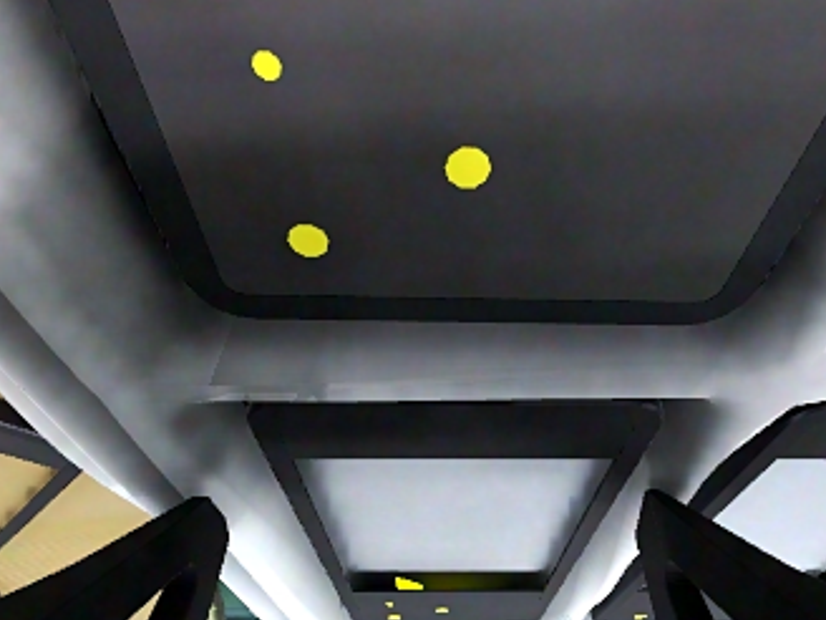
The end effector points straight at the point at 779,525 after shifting 0.100 meters right and 0.032 meters down.
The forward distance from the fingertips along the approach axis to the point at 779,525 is 0.027 meters.
